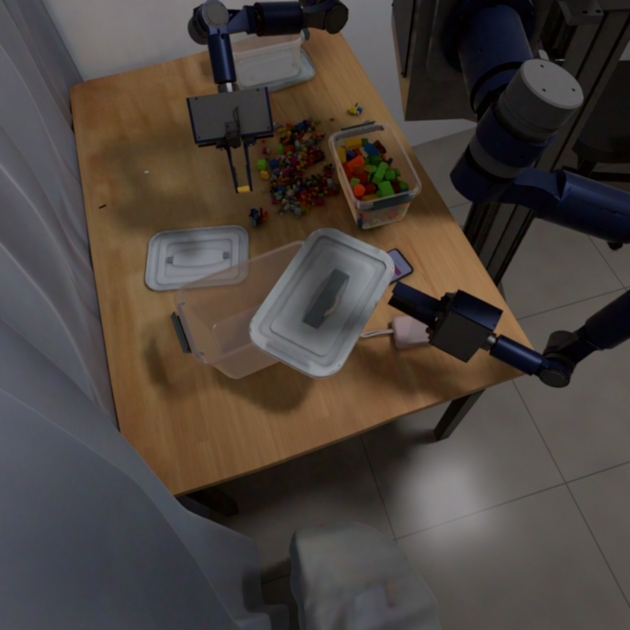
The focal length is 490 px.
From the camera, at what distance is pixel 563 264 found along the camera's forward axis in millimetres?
2037

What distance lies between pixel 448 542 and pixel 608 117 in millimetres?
1570

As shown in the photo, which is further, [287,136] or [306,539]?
[287,136]

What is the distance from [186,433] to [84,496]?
2.042 ft

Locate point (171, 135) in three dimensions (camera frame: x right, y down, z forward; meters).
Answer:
(-0.422, -0.528, 1.447)

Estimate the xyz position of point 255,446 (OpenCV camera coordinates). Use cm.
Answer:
(-12.2, 26.9, 100.6)

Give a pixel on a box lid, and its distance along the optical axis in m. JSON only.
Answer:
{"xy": [360, 283], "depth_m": 0.986}

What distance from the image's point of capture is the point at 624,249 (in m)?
2.058

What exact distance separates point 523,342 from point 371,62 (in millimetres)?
1351

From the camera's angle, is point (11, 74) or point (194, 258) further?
point (194, 258)

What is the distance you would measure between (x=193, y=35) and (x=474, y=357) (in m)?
0.870

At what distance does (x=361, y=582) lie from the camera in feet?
3.325

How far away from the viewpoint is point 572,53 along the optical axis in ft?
2.644

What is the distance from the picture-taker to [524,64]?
0.517 meters

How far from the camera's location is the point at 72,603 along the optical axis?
390 millimetres

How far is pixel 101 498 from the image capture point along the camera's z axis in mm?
442

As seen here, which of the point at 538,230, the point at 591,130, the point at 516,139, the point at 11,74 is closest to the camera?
the point at 516,139

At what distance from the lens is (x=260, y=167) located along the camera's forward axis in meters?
1.356
